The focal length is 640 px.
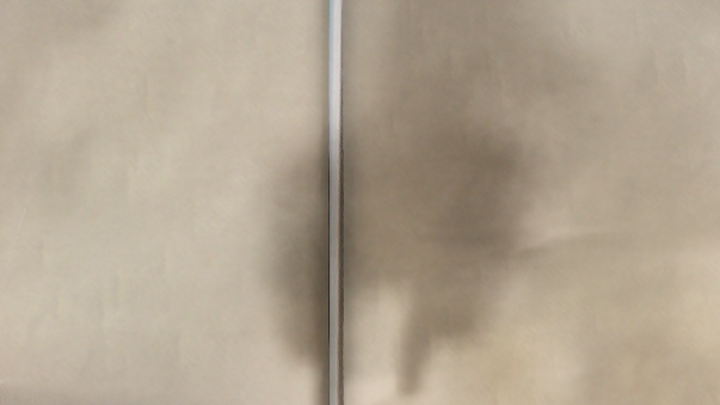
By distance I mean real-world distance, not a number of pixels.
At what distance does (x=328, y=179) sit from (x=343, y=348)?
0.060 m

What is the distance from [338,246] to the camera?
22.9cm

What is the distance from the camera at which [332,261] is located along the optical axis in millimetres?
228

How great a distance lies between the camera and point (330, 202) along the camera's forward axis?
9.07 inches

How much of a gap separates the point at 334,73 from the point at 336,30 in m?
0.016

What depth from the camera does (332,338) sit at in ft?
0.736

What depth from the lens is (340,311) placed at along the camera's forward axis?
226 mm

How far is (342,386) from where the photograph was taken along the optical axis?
8.76 inches

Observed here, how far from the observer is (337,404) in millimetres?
222

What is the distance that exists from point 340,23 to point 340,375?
127mm

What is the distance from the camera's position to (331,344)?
0.224 metres

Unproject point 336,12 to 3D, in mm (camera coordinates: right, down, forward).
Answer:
(-9, -70, 239)

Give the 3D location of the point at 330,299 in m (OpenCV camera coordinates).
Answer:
(-0.010, 0.034, 0.226)

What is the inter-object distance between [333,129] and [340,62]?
2.5 centimetres

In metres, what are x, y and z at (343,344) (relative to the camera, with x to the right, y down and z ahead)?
(-0.006, 0.050, 0.225)

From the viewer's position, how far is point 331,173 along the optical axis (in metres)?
0.232
